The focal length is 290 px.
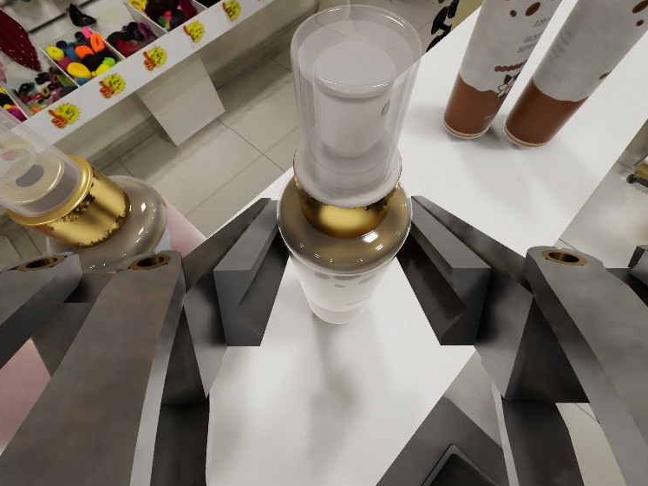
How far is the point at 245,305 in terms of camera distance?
0.218 ft

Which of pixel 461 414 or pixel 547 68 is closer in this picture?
pixel 547 68

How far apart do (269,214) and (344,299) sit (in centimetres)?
4.7

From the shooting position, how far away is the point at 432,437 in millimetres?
1076

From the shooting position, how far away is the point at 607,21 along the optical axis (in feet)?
0.525

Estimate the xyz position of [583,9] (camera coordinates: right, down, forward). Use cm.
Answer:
(15.0, -13.5, 16.7)

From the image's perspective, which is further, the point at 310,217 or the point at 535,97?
the point at 535,97

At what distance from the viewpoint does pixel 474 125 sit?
240 millimetres

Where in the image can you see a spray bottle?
(350, 272)

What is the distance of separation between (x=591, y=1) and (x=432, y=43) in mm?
707

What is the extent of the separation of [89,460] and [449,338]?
0.062 metres

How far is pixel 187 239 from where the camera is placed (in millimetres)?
128

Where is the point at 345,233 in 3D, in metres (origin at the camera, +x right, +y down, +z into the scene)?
(0.006, -0.003, 0.076)

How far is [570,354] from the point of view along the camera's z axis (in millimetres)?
31

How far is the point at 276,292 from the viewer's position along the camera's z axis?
3.33 inches

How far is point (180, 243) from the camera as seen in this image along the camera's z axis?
12.2 centimetres

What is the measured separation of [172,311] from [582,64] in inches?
10.28

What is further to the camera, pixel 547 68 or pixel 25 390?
pixel 547 68
